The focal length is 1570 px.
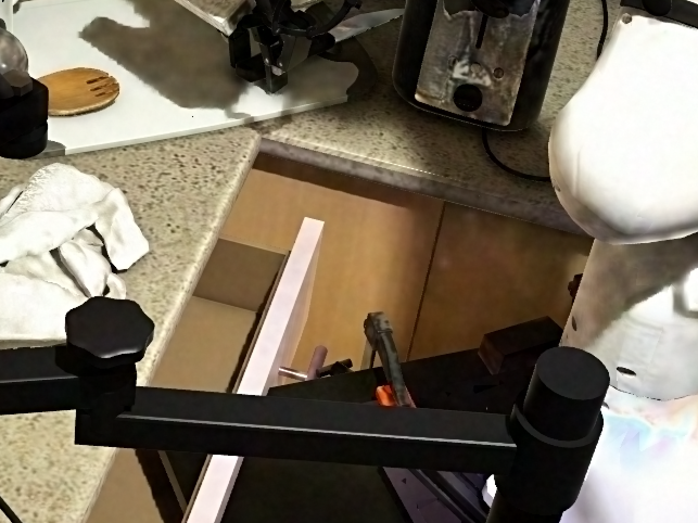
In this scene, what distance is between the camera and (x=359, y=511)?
3.964 ft

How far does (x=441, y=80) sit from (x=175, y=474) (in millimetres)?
477

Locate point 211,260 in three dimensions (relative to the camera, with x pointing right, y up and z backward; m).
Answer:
(-0.126, 0.001, -1.434)

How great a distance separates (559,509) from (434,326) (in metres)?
0.896

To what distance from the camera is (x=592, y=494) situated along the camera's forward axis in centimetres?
109.6

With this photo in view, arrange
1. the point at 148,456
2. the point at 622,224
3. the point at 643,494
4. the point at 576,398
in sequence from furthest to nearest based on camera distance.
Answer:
the point at 148,456 > the point at 643,494 > the point at 622,224 > the point at 576,398

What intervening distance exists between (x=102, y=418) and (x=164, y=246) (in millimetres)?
663

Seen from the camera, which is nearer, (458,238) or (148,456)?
(148,456)

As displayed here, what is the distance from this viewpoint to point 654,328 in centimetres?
103.3

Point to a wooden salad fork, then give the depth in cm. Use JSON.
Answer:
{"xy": [86, 84], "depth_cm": 143.7}

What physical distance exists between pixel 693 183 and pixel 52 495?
49.0cm

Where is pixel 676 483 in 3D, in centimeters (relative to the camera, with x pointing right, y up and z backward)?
(22.7, -15.4, -108.6)

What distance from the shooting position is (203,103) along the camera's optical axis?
1.452 m

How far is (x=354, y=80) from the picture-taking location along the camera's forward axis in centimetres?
151.7

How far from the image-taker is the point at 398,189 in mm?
1484

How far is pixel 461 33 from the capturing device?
4.706ft

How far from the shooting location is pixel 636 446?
1085 millimetres

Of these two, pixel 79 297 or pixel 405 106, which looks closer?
pixel 79 297
